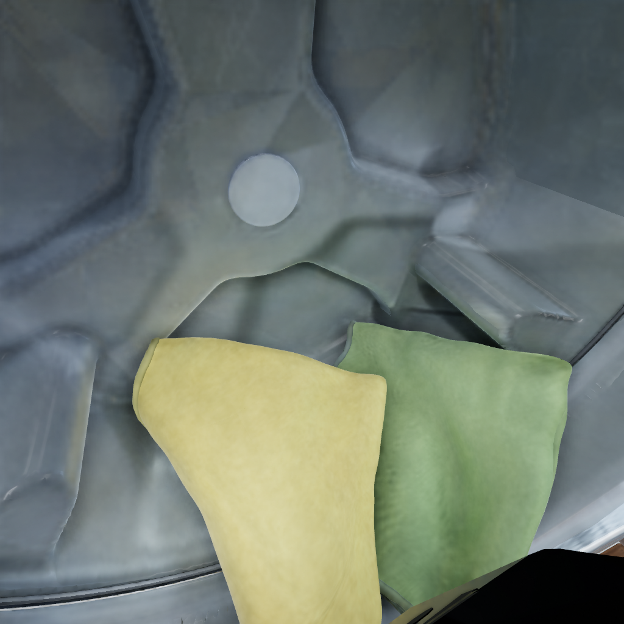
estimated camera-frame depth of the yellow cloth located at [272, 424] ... 13.6 cm
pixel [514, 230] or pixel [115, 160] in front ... pixel [115, 160]
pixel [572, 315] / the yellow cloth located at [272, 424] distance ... 12.2 cm
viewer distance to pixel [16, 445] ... 10.0 cm
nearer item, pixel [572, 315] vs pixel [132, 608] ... pixel [132, 608]
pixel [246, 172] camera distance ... 12.0 cm
